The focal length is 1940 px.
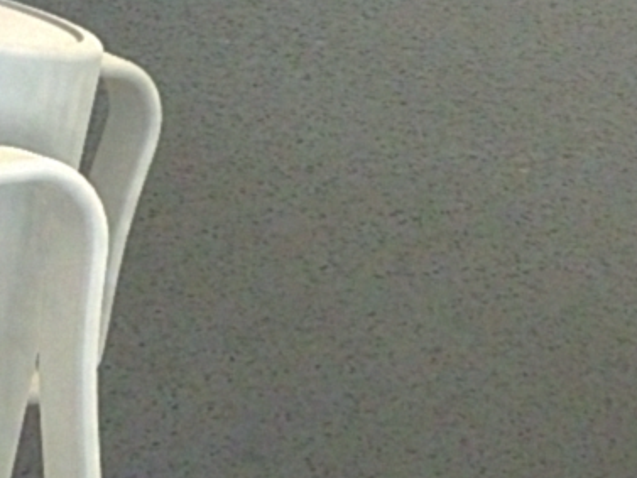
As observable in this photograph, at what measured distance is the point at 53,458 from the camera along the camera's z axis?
1.181ft

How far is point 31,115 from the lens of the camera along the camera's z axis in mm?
366

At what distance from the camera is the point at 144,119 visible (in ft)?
1.431

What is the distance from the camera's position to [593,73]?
2.572ft

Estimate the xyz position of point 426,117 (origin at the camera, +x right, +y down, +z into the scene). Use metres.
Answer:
(0.040, -0.045, 0.726)

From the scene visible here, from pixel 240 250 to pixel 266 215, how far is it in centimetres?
2.7

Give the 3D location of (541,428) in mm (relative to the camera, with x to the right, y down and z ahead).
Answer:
(63, 53, 543)

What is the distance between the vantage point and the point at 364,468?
516mm

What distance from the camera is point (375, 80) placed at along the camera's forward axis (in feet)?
2.468

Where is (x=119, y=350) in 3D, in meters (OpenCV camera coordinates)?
(-0.057, 0.032, 0.555)

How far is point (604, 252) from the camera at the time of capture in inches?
25.35

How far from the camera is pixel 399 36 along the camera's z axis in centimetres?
79.5

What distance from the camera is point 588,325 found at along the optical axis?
59.9cm
